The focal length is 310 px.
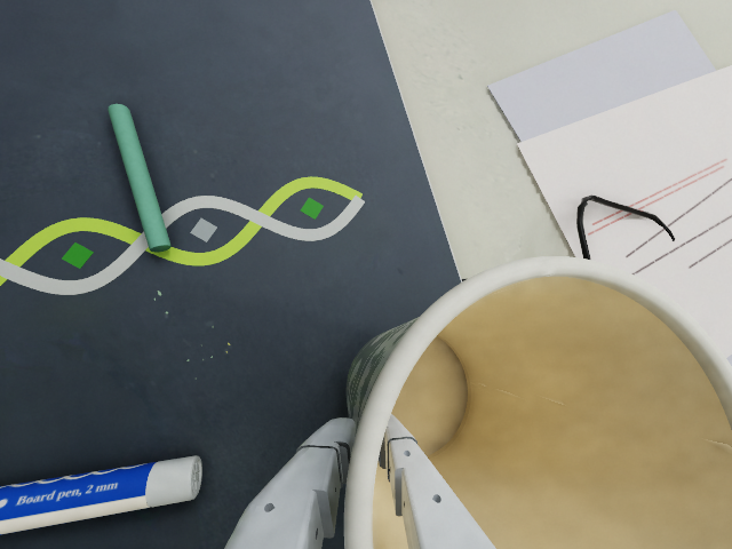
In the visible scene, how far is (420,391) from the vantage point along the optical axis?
0.143 metres

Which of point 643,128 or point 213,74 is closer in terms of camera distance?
point 213,74

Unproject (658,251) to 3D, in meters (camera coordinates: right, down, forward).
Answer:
(0.208, -0.017, 0.224)

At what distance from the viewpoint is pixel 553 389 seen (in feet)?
0.335

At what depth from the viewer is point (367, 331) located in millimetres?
176

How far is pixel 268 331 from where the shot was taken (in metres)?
0.167

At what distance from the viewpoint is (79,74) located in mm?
172

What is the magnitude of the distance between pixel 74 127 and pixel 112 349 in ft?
0.391

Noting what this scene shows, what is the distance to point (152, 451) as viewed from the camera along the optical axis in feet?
0.486

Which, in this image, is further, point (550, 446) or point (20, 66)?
point (20, 66)

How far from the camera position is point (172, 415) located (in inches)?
5.98

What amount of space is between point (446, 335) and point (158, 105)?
0.199 metres

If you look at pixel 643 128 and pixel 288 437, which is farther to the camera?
pixel 643 128

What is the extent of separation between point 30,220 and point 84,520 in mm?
143

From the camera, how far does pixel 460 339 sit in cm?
13.5

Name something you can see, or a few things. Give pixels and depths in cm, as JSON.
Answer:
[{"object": "green chalk stick", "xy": [151, 213], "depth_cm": 15.8}, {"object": "pale lavender paper sheet", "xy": [639, 63], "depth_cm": 25.5}, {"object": "blue white marker", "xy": [145, 492], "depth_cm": 13.1}]

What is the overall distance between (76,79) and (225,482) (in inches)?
8.89

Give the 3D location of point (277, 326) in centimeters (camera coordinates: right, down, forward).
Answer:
(-4.7, 2.8, 16.8)
